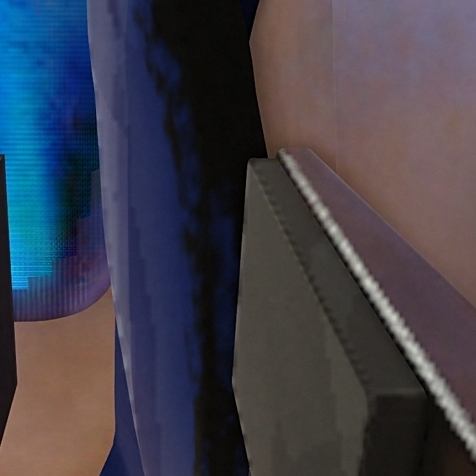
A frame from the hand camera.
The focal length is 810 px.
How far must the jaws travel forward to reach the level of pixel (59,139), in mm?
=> In the gripper's forward direction, the gap from the tips to pixel (59,139) measures 90 millimetres.
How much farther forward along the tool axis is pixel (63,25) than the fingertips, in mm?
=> To be level with pixel (63,25), the gripper must still advance 87 millimetres.
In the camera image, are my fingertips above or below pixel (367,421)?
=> In the camera image, the fingertips are above pixel (367,421).
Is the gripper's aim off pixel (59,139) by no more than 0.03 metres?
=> yes
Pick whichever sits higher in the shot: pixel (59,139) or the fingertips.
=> Pixel (59,139) is higher in the shot.
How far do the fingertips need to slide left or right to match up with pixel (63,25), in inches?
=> The off-center distance of pixel (63,25) from the gripper centerline is 0.5 inches to the left.
